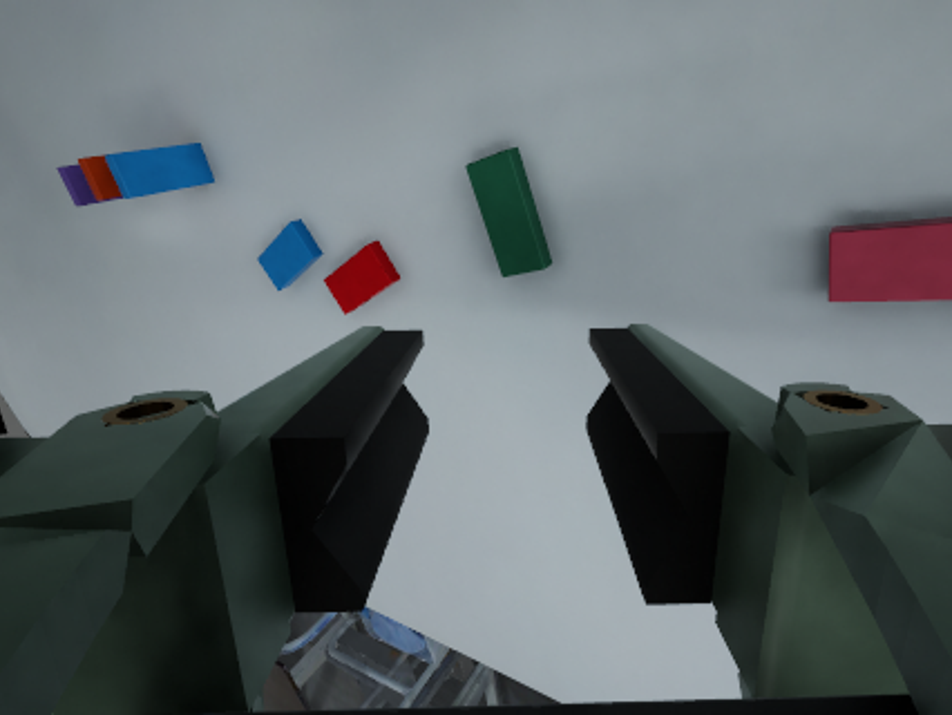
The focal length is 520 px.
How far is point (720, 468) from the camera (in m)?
0.055
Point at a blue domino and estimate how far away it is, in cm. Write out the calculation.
Pixel: (300, 255)
Edge pixels: (273, 239), (305, 271)
Apparent span = √((305 - 273)² + (271 - 239)²) = 45 px
Real span ≈ 2.5 cm
Distance = focal length × real span / apparent span = 520 × 2.5 / 45 = 28.9 cm
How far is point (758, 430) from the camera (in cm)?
5.1
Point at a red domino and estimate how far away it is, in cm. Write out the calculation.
Pixel: (374, 271)
Edge pixels: (349, 259), (374, 297)
Apparent span = √((374 - 349)² + (297 - 259)²) = 45 px
Real span ≈ 2.1 cm
Distance = focal length × real span / apparent span = 520 × 2.1 / 45 = 24.3 cm
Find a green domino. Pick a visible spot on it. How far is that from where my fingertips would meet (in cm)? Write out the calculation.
Where the fingertips would meet: at (507, 382), depth ≈ 10.3 cm
Green domino: at (510, 240), depth ≈ 19.7 cm
Forward = object depth - fingertip depth = 19.7 - 10.3 = 9.4 cm
Right of the fingertips ≈ -0.2 cm
Down from the fingertips ≈ -4.9 cm
Distance = √(forward² + right² + down²) = √(9.4² + (-0.2)² + (-4.9)²) = 10.6 cm
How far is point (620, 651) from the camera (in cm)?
28.7
